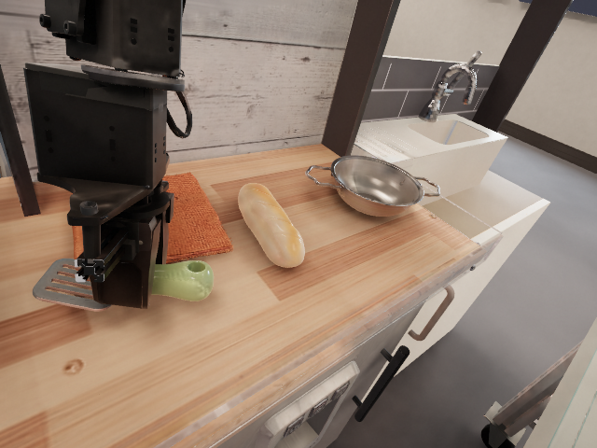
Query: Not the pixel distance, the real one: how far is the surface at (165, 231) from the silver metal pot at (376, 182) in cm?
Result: ~25.8 cm
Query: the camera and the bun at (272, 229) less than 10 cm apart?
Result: no
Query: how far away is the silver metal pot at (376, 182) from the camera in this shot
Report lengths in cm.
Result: ~37.7 cm
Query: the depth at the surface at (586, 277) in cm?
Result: ~127.9 cm
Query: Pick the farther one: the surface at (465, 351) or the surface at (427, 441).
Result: the surface at (465, 351)
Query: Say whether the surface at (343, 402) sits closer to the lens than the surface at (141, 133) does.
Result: no
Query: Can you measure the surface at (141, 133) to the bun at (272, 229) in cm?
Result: ~12.5 cm
